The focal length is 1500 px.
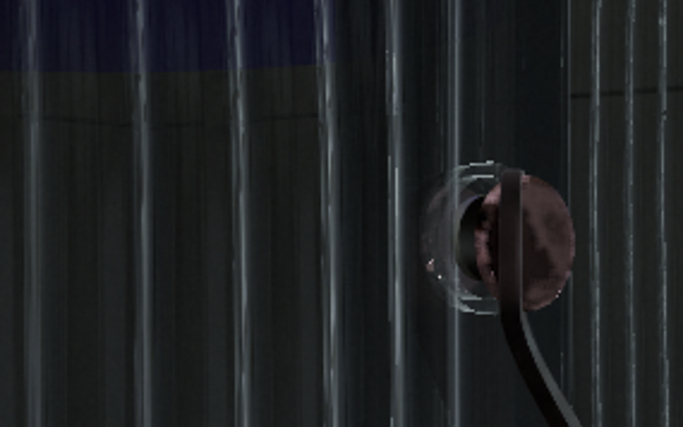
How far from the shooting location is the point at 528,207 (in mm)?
168

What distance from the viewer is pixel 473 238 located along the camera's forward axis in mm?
172

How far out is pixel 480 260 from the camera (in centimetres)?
16.4

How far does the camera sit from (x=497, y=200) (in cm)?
16.5
